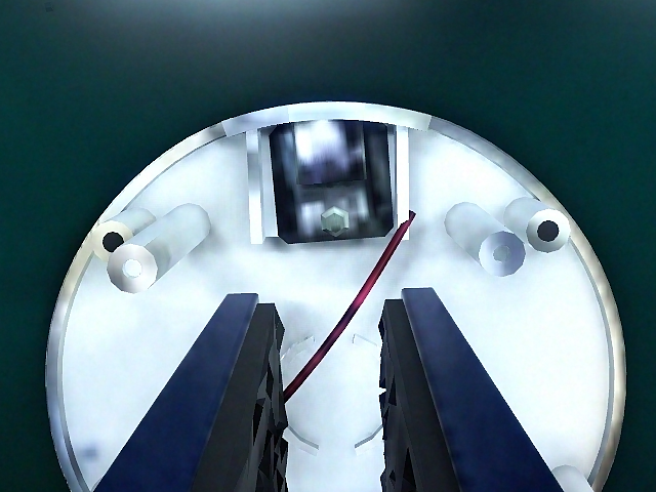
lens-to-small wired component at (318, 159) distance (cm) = 9.5
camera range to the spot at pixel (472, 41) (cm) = 10.8
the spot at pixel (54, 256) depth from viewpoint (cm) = 11.4
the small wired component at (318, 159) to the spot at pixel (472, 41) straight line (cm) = 3.1
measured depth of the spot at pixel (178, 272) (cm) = 11.1
